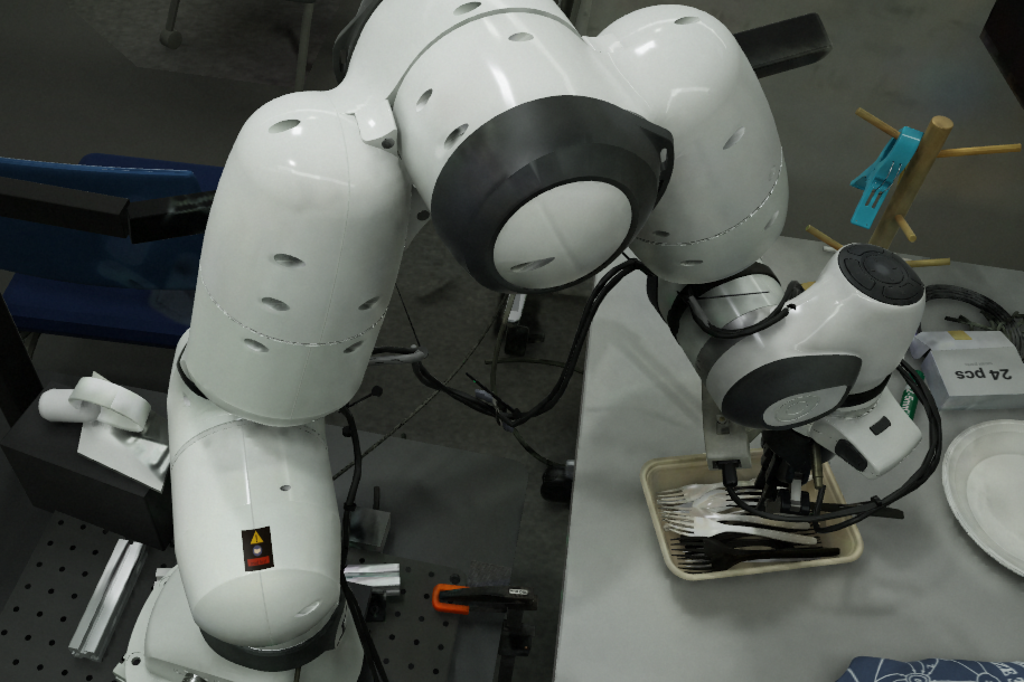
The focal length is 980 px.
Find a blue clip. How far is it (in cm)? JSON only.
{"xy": [864, 214], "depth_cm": 112.9}
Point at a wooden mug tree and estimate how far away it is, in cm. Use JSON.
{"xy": [910, 181], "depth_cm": 110.7}
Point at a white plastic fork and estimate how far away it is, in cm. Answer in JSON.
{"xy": [700, 529], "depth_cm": 108.9}
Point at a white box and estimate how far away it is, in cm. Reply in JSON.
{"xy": [996, 363], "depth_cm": 125.1}
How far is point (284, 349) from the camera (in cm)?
52.6
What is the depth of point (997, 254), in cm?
209.5
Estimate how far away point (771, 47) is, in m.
0.802
